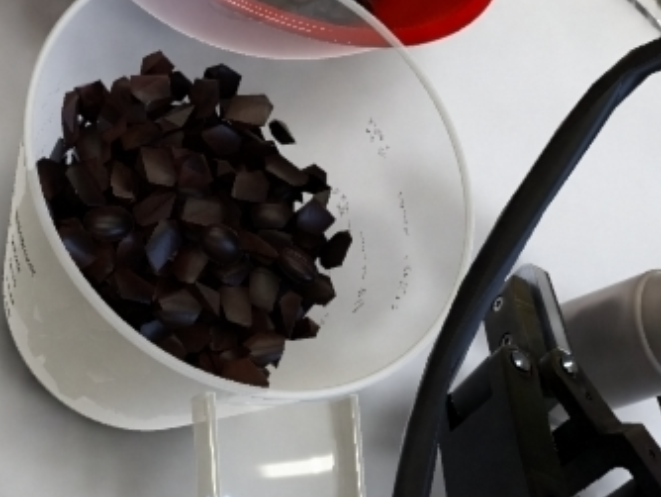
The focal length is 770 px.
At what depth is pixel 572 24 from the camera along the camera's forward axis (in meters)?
0.35

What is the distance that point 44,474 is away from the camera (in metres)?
0.17

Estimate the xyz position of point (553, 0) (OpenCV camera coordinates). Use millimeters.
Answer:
(107, -119, 345)

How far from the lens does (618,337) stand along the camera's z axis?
8.52 inches

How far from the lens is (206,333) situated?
161mm

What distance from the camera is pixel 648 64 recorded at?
10.5 centimetres

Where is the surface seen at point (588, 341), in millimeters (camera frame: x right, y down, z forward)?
(79, 29, 226)

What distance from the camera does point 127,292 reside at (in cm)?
15.2

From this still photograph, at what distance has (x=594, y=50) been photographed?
13.71 inches

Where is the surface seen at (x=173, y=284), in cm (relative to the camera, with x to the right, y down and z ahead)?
(-3.3, 0.8, 16.1)

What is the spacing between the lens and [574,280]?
0.926 ft

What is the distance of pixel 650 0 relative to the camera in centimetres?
39.5
